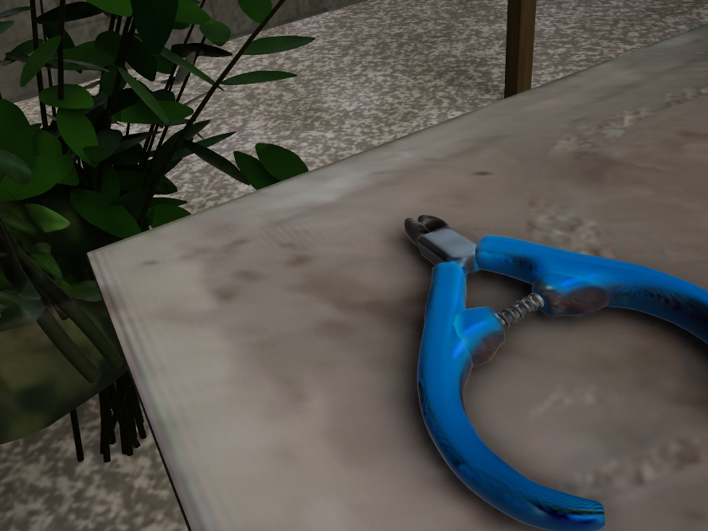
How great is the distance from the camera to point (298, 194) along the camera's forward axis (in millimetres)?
223

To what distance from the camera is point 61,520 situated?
106.7cm

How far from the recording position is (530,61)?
205.6 centimetres

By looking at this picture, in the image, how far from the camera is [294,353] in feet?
0.52

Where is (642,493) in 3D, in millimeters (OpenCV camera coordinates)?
(50, 40, 116)

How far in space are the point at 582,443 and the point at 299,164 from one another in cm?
84.4

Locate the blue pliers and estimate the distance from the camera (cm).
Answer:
(462, 450), 11.7 cm

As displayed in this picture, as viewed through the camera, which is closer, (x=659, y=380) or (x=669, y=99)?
(x=659, y=380)

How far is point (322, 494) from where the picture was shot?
0.13m

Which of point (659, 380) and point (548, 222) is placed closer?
point (659, 380)

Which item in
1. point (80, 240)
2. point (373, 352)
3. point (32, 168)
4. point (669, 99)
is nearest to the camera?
point (373, 352)

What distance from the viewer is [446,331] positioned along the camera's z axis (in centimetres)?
14.3

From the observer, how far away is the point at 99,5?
2.200ft

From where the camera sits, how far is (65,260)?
2.830ft

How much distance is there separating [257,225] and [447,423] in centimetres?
10.8

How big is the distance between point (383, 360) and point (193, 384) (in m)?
0.05

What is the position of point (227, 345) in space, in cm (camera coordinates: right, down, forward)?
(-3.2, 2.0, 16.5)

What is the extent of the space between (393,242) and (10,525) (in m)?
1.13
